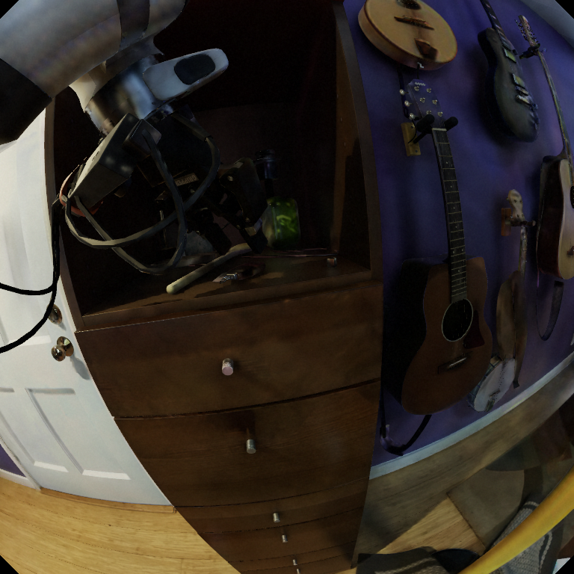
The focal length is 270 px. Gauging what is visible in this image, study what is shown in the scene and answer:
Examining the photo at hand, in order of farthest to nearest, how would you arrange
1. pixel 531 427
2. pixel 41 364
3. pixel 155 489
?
pixel 531 427 > pixel 155 489 > pixel 41 364

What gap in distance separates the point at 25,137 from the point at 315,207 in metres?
0.88

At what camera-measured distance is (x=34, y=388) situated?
2.121 ft

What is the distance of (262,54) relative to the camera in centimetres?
32.0

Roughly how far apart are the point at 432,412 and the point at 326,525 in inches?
18.07

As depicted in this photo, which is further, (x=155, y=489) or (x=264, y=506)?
(x=155, y=489)

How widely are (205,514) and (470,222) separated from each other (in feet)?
3.48

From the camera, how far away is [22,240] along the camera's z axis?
1.781 ft

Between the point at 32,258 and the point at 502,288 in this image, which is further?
the point at 502,288

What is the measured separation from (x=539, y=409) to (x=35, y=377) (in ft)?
8.24

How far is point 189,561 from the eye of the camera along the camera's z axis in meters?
0.63

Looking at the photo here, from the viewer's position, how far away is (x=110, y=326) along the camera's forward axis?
0.799 ft

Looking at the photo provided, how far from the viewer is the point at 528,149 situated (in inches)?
27.99

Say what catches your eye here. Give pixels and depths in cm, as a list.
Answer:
- acoustic guitar [451, 339]: 76.9 cm
- mandolin [418, 28]: 45.5 cm
- dark wooden furniture [208, 467]: 31.3 cm

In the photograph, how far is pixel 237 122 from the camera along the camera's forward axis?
54.3 cm

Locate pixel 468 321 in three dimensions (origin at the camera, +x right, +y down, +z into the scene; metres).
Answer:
(0.607, 0.116, 0.757)

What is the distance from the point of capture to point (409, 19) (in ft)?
1.44

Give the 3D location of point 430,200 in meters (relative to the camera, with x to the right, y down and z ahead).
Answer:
(0.430, -0.258, 0.702)
